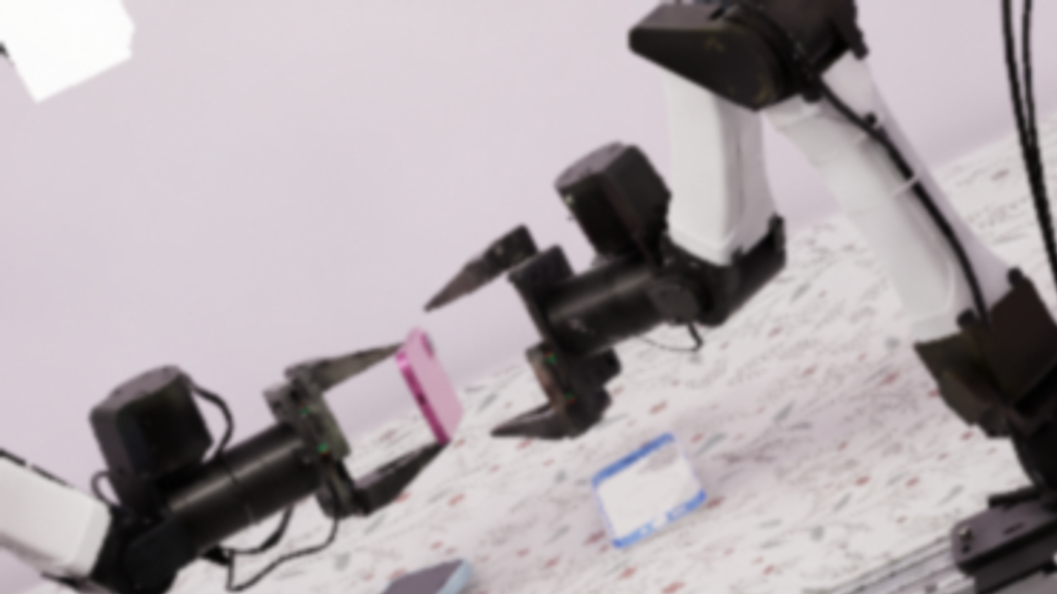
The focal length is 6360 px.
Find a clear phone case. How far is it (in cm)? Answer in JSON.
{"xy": [624, 506], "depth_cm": 464.8}
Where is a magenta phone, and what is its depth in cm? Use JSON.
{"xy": [418, 361], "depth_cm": 447.5}
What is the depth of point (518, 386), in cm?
497.9
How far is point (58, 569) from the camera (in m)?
4.354
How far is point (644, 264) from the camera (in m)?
4.398
